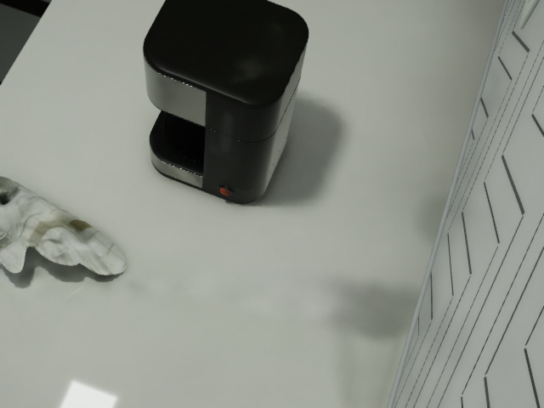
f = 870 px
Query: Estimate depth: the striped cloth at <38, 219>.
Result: 107.7 cm
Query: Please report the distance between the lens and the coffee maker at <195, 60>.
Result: 96.0 cm
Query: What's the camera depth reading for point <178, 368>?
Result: 106.9 cm
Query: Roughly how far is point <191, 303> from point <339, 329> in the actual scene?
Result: 19.0 cm
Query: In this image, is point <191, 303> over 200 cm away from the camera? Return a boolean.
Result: False
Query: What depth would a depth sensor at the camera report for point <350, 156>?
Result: 122.0 cm
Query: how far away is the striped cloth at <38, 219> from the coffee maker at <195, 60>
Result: 29.4 cm
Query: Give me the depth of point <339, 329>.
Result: 111.1 cm
